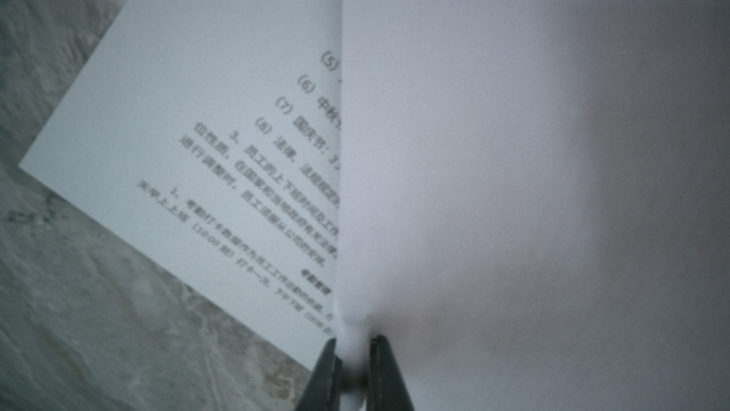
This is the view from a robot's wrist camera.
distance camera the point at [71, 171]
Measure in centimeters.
around 10.9cm
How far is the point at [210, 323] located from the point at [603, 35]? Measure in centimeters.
around 17.9cm
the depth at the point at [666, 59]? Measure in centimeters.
around 7.2cm
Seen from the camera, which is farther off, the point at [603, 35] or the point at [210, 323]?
the point at [210, 323]
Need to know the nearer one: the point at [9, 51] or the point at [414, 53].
the point at [414, 53]
